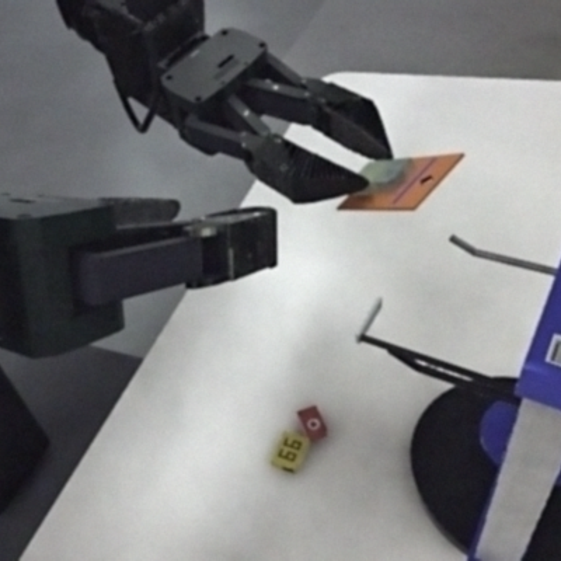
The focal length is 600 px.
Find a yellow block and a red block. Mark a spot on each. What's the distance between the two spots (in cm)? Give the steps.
Yellow block: pixel (289, 457), depth ≈ 44.3 cm
Red block: pixel (312, 428), depth ≈ 45.5 cm
Offset in the image plane ≈ 2.6 cm
Depth offset = 45.5 − 44.3 = 1.2 cm
Total distance = √(offset in the image plane² + depth offset²) = √(2.6² + 1.2²) = 2.9 cm
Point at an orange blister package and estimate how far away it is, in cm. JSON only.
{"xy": [386, 194], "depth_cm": 38.9}
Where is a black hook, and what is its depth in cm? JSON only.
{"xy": [368, 321], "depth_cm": 31.2}
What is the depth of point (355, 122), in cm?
41.3
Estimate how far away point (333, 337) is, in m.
0.53
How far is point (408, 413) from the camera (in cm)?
46.4
